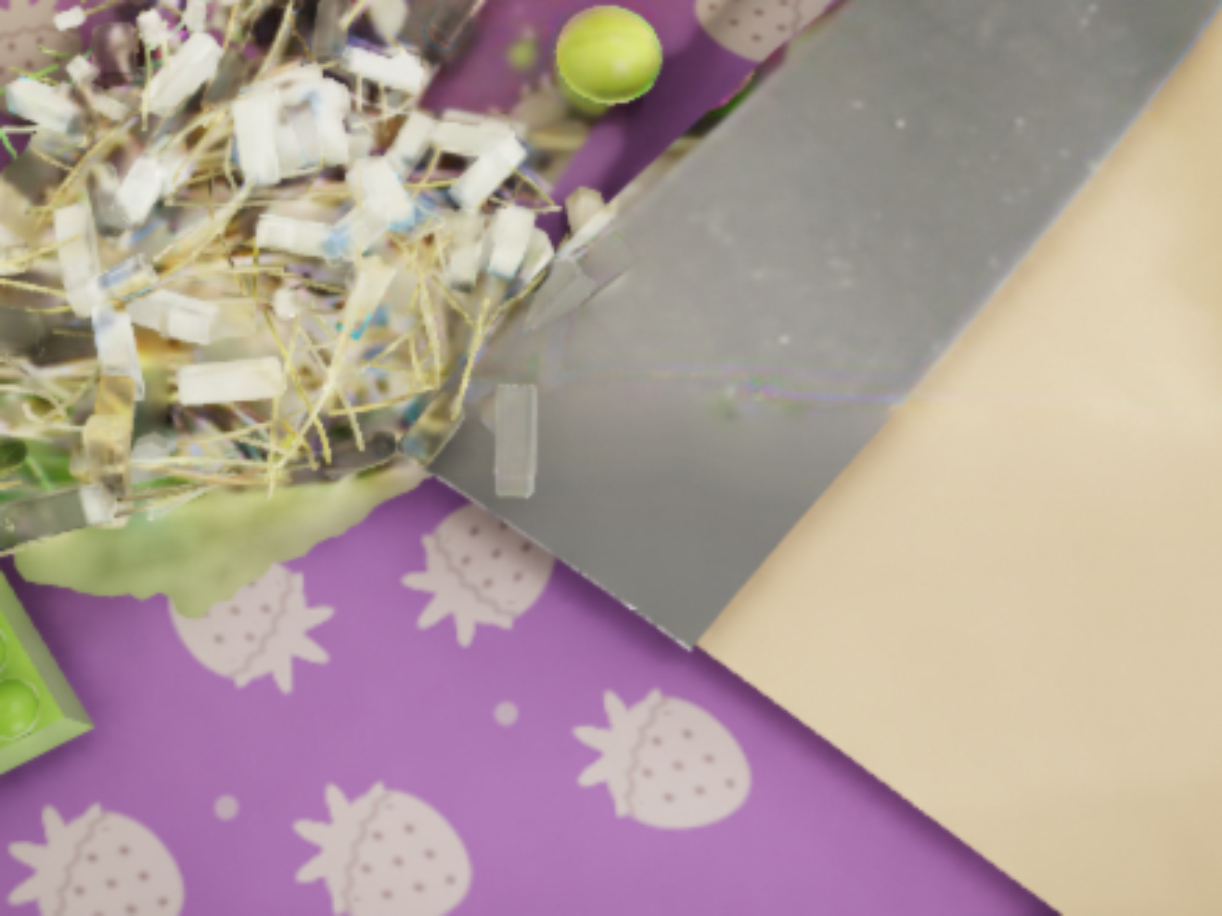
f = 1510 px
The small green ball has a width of 31 mm.
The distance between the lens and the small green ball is 437 mm.
